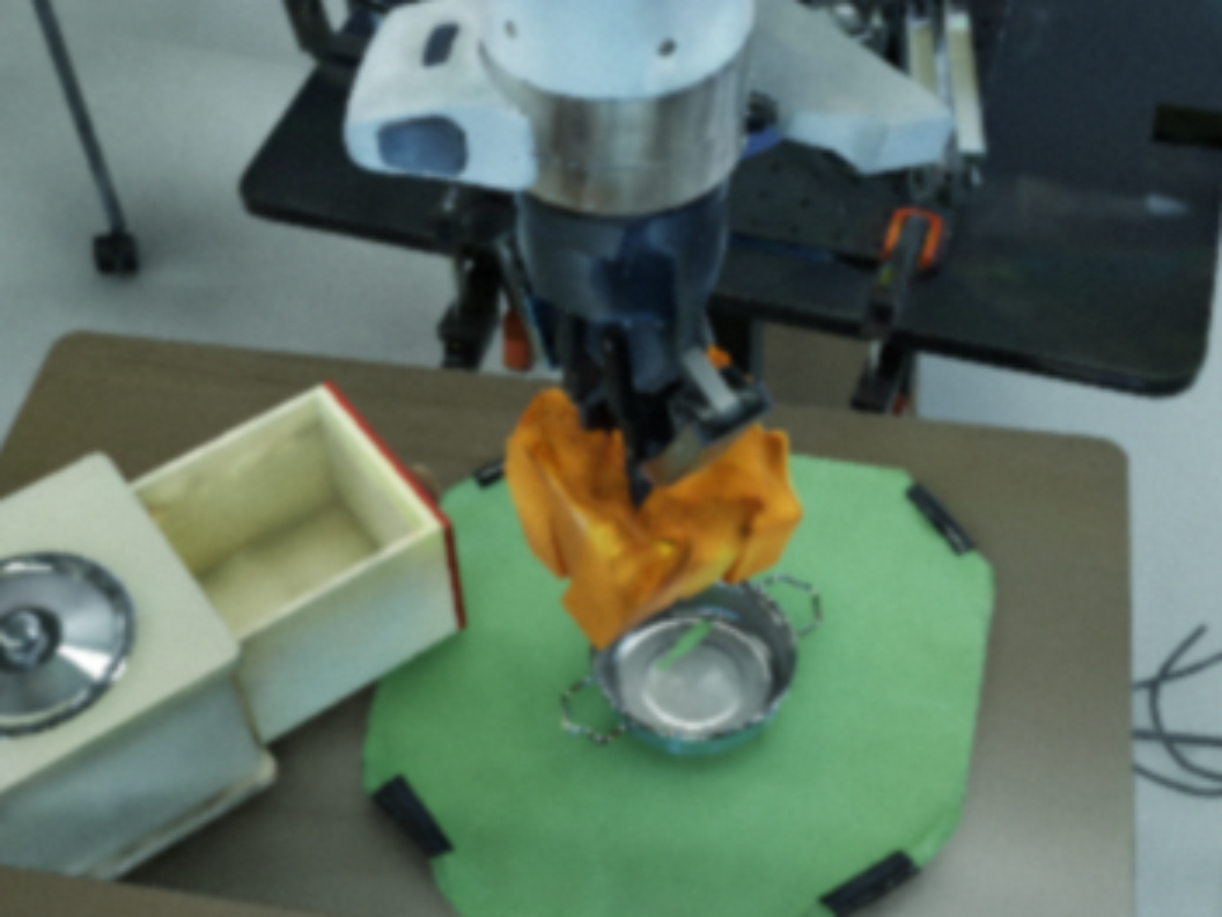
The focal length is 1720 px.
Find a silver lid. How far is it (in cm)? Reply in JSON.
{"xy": [50, 602], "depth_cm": 77.2}
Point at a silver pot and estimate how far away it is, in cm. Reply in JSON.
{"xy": [720, 713], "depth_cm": 85.0}
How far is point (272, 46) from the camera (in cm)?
238.2
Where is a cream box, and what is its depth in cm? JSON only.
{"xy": [300, 512], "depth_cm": 91.7}
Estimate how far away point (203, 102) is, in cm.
231.1
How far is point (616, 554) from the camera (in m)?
0.69
